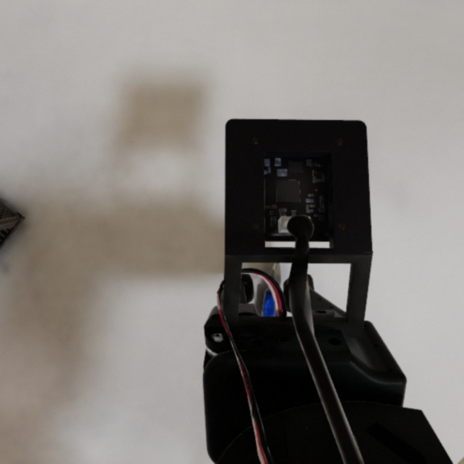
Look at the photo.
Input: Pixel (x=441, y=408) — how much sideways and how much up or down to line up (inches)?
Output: Right: 5.0 inches, down: 4.0 inches
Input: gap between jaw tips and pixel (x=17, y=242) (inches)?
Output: 6.0 inches
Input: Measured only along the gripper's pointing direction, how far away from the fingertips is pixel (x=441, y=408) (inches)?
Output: 0.3 inches
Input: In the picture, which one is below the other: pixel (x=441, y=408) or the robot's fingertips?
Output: Pixel (x=441, y=408)
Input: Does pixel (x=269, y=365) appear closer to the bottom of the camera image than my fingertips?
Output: Yes
